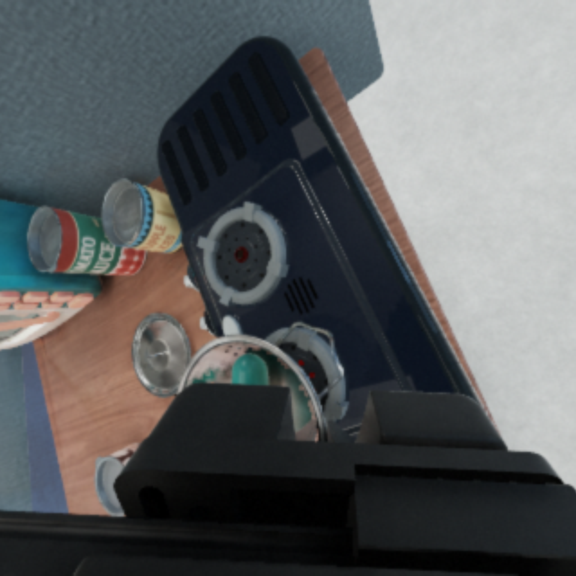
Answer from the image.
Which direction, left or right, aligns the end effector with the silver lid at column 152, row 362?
Left.
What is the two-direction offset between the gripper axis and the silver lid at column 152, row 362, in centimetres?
Left by 20.7 cm and down by 8.2 cm.
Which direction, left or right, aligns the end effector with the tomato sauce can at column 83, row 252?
Left.
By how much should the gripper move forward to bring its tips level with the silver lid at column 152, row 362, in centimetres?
15.0 cm.
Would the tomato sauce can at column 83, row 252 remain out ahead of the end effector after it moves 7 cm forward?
Yes.
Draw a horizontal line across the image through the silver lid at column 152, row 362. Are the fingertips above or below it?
Below.
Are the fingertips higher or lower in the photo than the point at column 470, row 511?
Higher.
